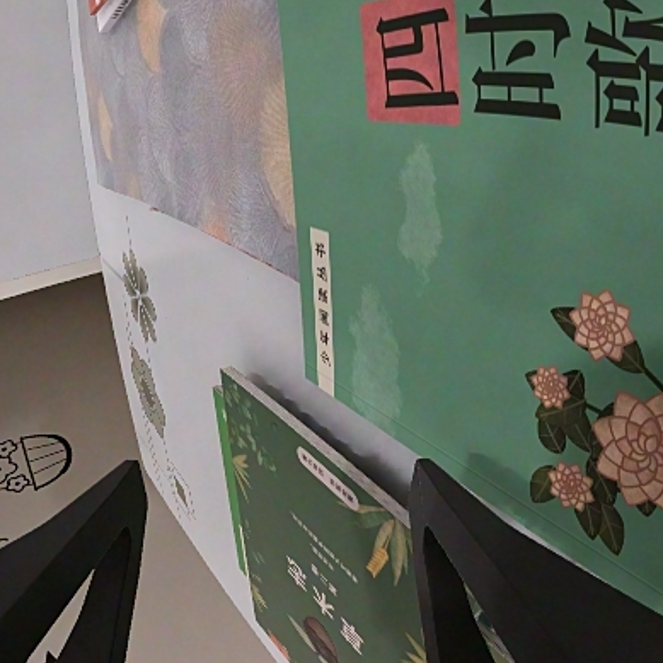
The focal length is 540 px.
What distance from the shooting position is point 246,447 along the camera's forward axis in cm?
27.1

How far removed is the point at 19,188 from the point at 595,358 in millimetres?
513

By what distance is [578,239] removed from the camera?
0.10 m

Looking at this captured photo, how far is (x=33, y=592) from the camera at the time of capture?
5.8 cm

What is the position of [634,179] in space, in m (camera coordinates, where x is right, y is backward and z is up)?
(0.058, -0.089, 0.028)

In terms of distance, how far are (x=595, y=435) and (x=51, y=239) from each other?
0.52 metres

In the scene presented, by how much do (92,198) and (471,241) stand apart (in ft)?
1.52

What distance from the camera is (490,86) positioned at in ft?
0.35

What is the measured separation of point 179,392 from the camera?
413 millimetres

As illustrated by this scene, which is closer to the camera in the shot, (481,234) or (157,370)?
(481,234)

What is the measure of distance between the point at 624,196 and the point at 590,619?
0.245 feet

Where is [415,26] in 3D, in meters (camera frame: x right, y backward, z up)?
(0.022, -0.117, 0.074)

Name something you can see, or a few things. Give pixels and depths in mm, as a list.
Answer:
- dark green book [336,633]: 250 mm

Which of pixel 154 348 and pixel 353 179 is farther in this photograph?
pixel 154 348

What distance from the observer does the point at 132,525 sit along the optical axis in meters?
0.10

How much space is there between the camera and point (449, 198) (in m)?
0.13

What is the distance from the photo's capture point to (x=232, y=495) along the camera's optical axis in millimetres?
339

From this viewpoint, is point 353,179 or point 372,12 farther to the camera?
point 353,179
